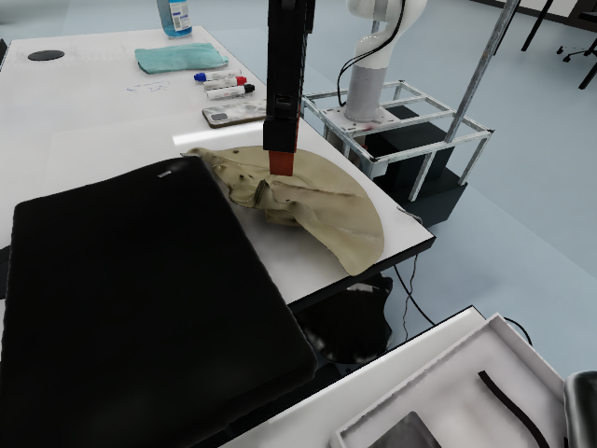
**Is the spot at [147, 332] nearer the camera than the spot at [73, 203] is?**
Yep

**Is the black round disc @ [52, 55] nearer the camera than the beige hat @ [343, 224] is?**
Nope

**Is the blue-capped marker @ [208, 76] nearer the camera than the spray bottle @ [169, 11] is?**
Yep

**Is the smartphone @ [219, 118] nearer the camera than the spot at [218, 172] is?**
Nope

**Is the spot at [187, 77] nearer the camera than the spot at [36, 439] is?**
Nope

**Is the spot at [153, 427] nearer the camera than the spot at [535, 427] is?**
Yep

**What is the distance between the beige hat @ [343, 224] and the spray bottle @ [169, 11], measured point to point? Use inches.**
39.3 inches

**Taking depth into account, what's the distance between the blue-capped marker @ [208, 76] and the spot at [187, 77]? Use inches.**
2.8 inches

